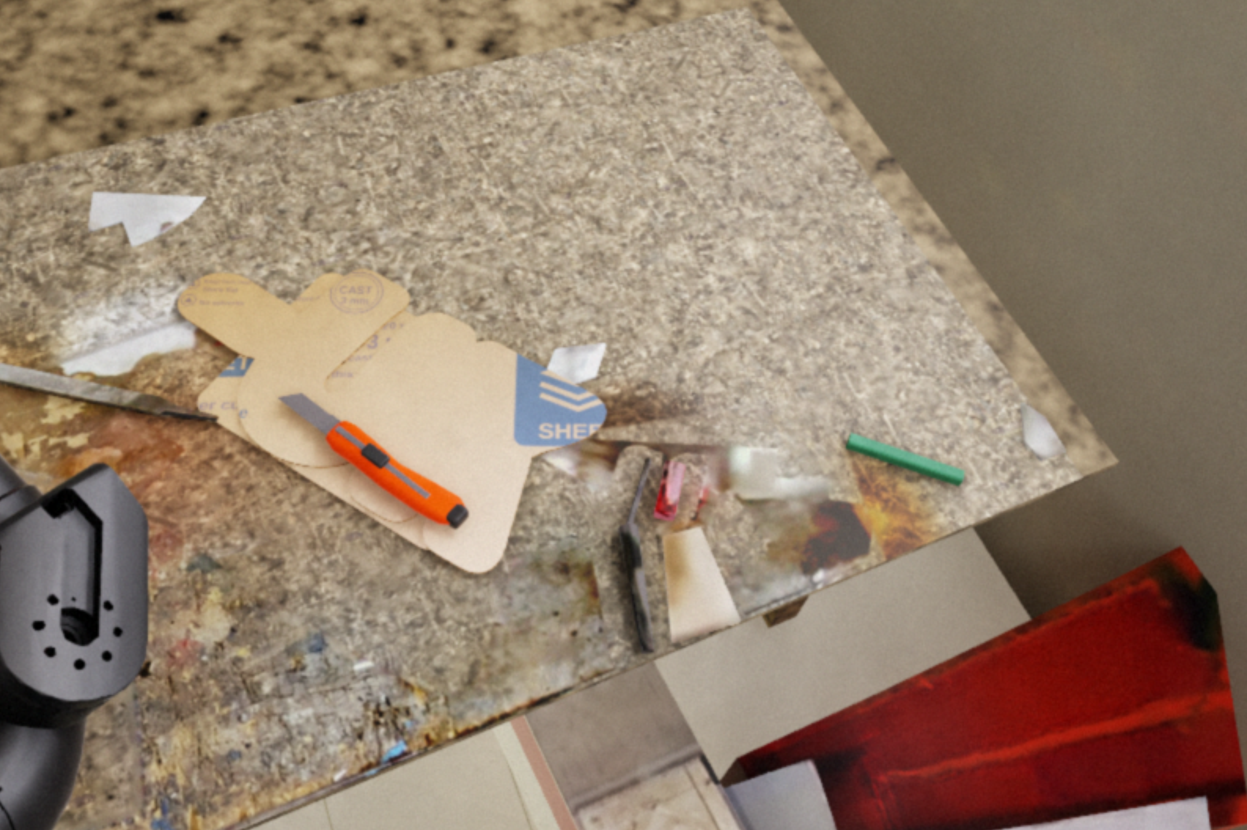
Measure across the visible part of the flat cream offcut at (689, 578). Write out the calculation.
Actual size ≈ 9.7 cm
Opposite edges: (676, 533), (706, 633)
Apparent size = √((706 − 676)² + (633 − 533)²) = 104 px
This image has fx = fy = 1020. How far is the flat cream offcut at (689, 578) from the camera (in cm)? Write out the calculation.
Distance from the camera = focal length × actual size ÷ apparent size = 1020 × 9.7 ÷ 104 = 95.1 cm
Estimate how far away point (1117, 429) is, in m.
1.626
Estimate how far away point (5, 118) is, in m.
1.159
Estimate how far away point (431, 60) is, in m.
1.277
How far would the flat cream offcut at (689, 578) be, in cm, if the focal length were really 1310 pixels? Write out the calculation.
Distance from the camera = focal length × actual size ÷ apparent size = 1310 × 9.7 ÷ 104 = 122.2 cm
